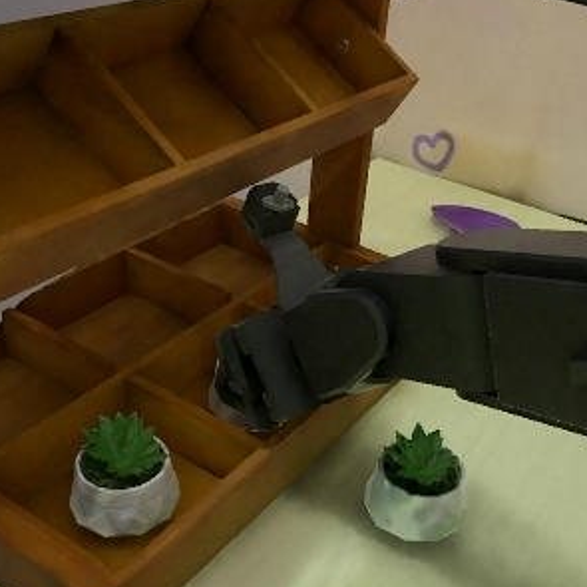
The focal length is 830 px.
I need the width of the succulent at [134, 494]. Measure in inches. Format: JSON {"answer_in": 2}
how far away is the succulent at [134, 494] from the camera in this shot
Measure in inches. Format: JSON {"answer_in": 19}
